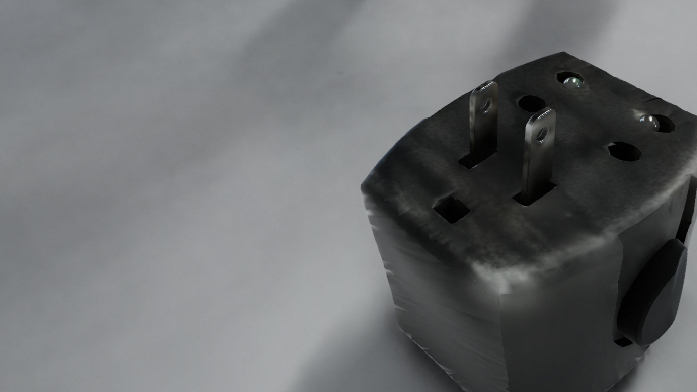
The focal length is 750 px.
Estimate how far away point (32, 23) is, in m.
0.310
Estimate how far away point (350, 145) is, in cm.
23.1
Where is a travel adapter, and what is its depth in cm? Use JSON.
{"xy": [493, 223], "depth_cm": 13.2}
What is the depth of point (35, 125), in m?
0.257
